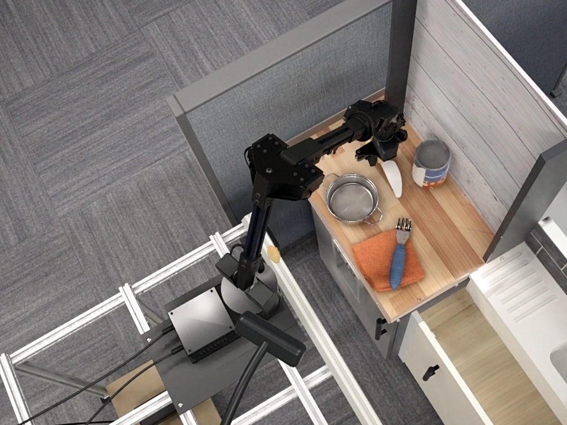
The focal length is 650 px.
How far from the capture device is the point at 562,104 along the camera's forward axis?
6.292 feet

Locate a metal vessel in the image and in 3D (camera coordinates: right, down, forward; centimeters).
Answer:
(352,195), at (13.1, -3.3, 123.4)

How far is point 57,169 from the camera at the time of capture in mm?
2026

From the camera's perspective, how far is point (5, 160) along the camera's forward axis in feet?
6.756

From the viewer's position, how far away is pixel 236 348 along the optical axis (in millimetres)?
1151

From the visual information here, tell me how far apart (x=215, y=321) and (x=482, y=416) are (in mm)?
512

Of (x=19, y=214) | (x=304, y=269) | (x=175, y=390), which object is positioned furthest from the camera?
(x=19, y=214)

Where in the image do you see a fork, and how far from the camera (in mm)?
(398, 263), 1155 mm

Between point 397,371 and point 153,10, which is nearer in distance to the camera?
point 397,371

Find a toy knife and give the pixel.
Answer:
(393, 175)

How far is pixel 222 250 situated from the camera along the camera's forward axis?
123.3cm

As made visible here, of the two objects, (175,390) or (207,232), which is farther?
(207,232)

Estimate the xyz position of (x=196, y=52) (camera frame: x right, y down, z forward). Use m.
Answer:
(-0.283, -0.521, 2.131)

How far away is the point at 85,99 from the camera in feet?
6.924

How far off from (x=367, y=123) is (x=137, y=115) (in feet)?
4.021

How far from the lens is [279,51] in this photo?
1.093m

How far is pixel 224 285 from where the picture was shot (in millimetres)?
1109

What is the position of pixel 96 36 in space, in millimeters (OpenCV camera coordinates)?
(-630, -593, 2200)

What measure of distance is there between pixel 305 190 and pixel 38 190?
1.380 meters

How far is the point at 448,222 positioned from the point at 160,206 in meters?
1.001
